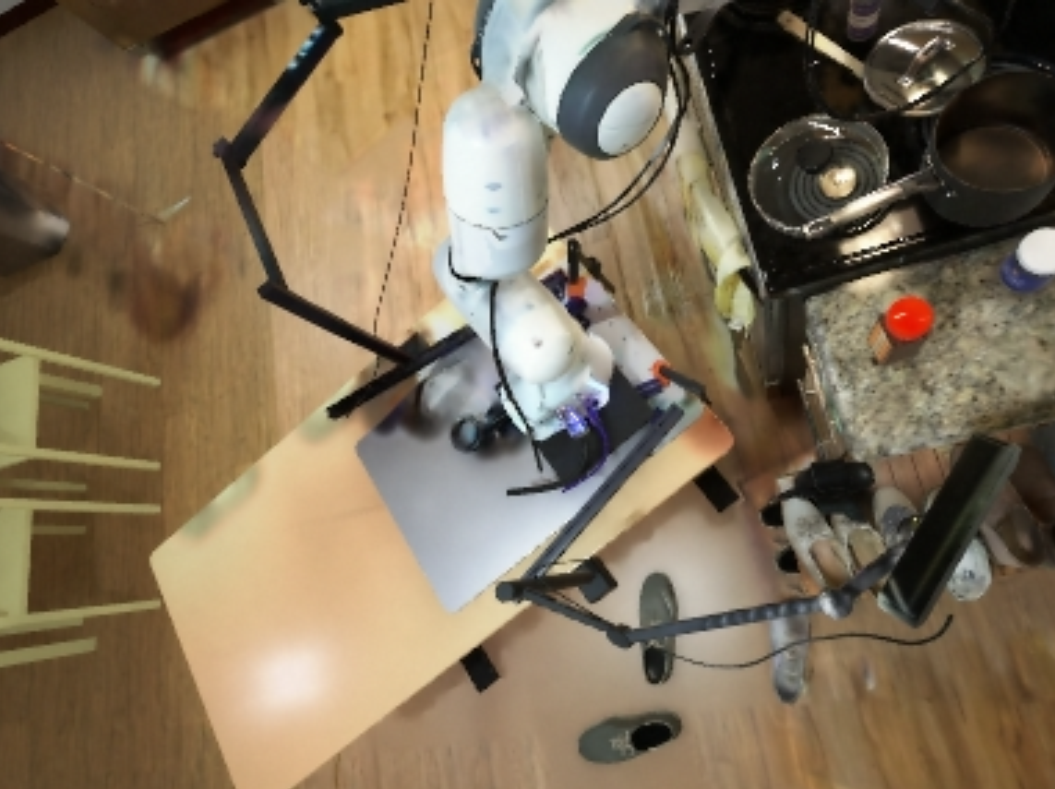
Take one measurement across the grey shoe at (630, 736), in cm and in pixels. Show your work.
True size ≈ 30.7 cm
Edges: (579, 747), (681, 726)
Size in pixels = √((681 − 579)² + (747 − 726)²) = 104 px
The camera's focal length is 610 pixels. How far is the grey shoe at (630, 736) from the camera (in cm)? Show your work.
Depth = focal length × true size ÷ size in pixels = 610 × 30.7 ÷ 104 = 180.1 cm
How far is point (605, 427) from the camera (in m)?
1.089
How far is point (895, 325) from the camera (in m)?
0.836
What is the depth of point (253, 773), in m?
1.209
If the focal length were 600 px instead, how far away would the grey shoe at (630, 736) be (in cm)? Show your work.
Depth = focal length × true size ÷ size in pixels = 600 × 30.7 ÷ 104 = 177.1 cm
